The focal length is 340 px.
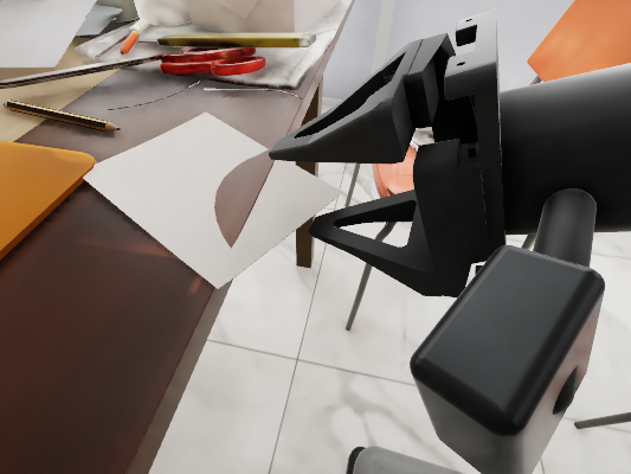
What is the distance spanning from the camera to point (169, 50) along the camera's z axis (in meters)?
0.317

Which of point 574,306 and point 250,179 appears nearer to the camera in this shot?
point 574,306

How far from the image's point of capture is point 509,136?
112 millimetres

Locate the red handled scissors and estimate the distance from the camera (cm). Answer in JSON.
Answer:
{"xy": [218, 57], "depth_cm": 28.6}

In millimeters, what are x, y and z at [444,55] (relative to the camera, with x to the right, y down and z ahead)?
(50, -71, 131)

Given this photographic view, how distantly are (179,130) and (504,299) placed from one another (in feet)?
0.733

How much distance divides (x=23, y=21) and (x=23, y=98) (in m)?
0.108

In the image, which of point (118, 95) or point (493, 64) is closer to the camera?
point (493, 64)

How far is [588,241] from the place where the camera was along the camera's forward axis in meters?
0.094

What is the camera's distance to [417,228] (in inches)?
6.67

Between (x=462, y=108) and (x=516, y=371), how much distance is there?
121mm

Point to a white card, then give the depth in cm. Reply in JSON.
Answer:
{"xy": [181, 217], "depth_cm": 17.8}

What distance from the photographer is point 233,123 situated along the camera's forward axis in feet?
0.799

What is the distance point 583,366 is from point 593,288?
0.026m

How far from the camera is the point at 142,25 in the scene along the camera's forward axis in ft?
1.129

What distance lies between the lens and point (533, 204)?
0.114m

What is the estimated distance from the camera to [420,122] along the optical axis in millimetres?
124

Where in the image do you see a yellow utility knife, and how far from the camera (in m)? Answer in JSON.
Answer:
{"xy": [265, 40], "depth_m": 0.285}

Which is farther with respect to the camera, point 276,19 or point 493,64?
point 276,19

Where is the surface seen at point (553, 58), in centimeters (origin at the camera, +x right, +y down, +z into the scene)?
(54.0, -40.4, 76.2)
